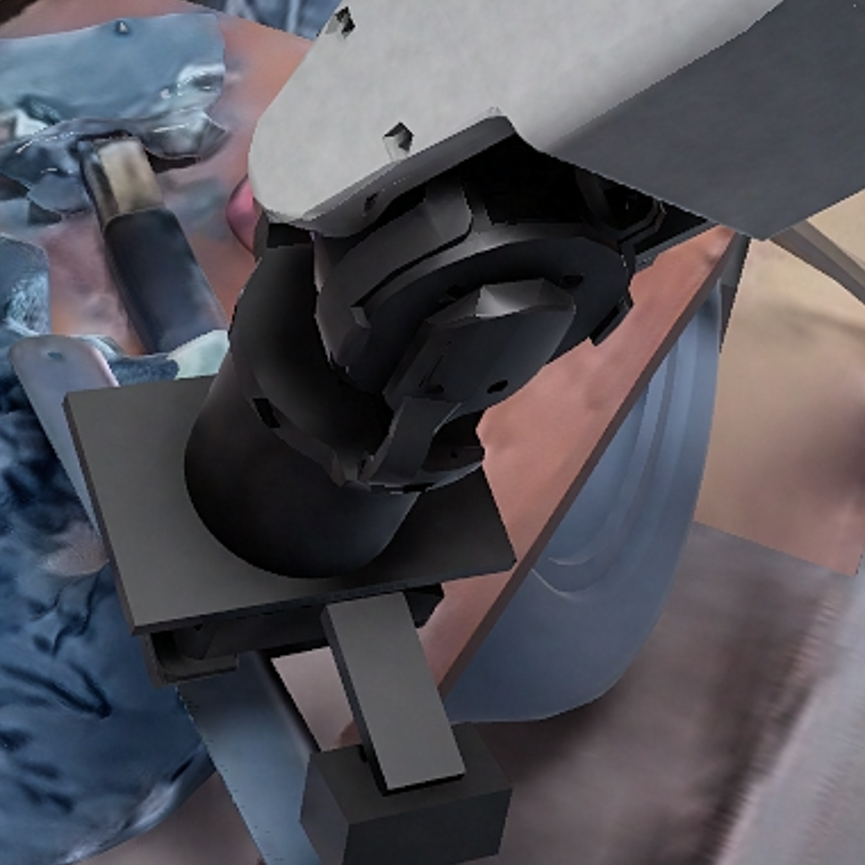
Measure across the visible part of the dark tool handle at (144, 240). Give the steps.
True span ≈ 3.2 cm
Opposite edges: (107, 259), (179, 223)
Span in pixels = √((179 - 107)² + (259 - 223)²) = 80 px
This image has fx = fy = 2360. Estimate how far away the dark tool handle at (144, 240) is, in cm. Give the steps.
Depth = focal length · true span / span in pixels = 2360 · 3.2 / 80 = 94.4 cm
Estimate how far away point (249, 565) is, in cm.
57.7
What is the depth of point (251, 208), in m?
0.99
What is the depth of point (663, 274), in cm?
99.4
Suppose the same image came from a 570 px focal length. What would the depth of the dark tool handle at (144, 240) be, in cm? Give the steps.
Depth = focal length · true span / span in pixels = 570 · 3.2 / 80 = 22.8 cm
